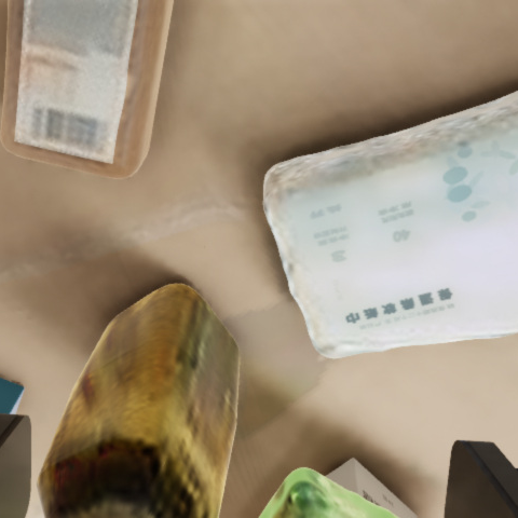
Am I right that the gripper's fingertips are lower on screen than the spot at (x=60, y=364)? Yes.
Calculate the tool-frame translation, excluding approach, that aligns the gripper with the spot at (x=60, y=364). Left by 98 mm, down by 57 mm.
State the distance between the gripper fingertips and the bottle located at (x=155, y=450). Approx. 108 mm.
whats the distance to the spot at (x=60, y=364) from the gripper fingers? Approx. 256 mm.
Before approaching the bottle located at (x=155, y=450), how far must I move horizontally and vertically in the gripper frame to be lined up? Left by 29 mm, down by 43 mm.
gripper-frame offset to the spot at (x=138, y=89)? Left by 39 mm, up by 86 mm, forward by 138 mm.
